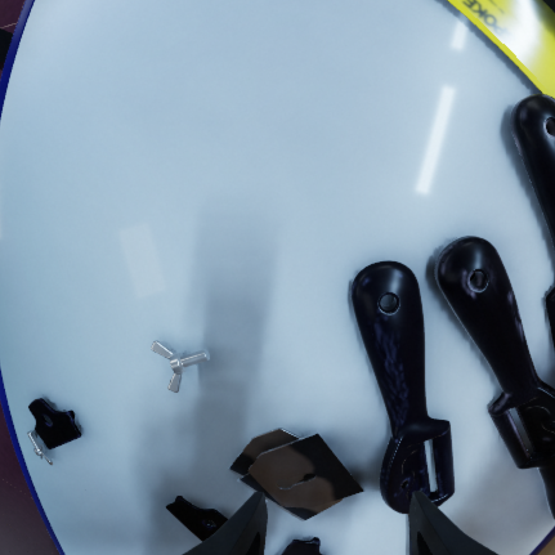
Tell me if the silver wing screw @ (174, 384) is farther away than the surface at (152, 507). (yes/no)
no
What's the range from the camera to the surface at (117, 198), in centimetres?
Around 13.8 centimetres.
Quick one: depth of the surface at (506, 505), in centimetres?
The camera is 15.0 centimetres from the surface at (506, 505).
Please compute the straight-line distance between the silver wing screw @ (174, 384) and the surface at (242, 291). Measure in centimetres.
My estimate is 5.2 centimetres.
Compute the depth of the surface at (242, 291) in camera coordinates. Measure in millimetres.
Estimated at 139 millimetres.
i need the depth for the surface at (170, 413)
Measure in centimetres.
It's about 16.2 centimetres away.
